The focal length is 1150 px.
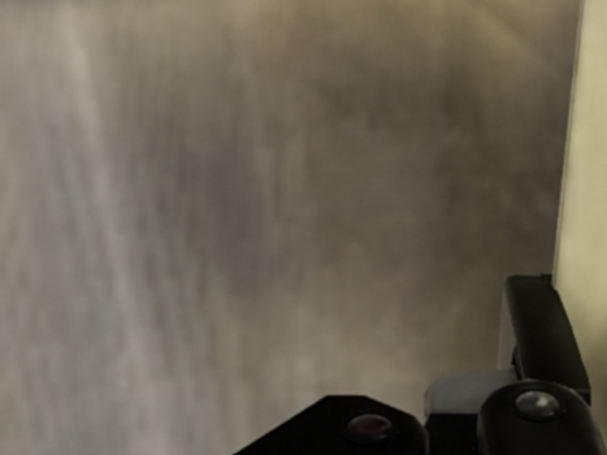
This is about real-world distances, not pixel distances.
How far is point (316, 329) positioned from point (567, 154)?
7.3 cm

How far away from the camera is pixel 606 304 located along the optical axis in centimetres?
15.7

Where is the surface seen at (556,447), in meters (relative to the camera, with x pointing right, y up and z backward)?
(0.025, -0.022, -0.113)

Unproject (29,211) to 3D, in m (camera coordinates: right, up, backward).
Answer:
(-0.048, 0.003, -0.206)

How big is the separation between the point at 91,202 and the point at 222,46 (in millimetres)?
36

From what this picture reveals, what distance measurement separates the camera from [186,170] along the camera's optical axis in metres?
0.202

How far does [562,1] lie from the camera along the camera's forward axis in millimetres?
190

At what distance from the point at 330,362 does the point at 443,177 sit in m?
0.041

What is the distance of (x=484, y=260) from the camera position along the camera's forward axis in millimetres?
205

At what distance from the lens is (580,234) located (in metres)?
0.154

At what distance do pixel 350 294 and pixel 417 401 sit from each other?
0.025 meters

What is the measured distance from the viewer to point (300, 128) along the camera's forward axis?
0.199 meters

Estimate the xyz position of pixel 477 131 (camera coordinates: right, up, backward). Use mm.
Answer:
(30, 16, -197)

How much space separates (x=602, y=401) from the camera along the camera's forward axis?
0.161m

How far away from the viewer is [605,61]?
0.147 metres

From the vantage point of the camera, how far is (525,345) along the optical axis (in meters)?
0.141
